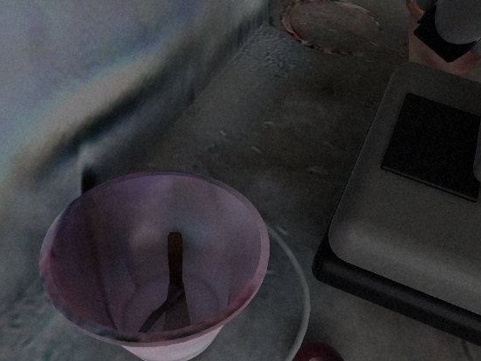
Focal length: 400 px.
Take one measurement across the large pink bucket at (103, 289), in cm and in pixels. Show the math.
True span ≈ 24.6 cm
Opposite edges: (128, 350), (243, 195)
Span in the image = √((243 − 128)² + (350 − 195)²) = 193 px
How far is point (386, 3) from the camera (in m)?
1.335
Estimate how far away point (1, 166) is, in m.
0.521
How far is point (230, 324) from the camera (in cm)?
65.6
